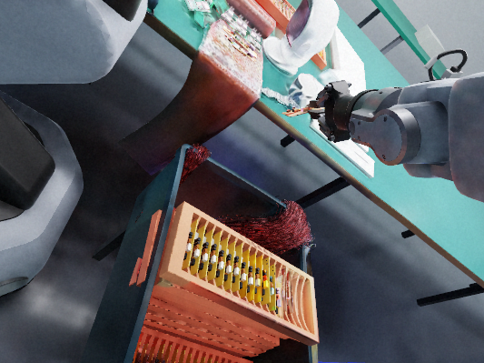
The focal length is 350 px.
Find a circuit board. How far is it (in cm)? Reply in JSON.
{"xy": [245, 45], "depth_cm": 81.1}
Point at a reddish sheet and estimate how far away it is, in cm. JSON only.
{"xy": [208, 94], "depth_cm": 76.1}
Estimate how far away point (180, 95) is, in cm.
79.8
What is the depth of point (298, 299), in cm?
77.6
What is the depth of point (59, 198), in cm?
87.2
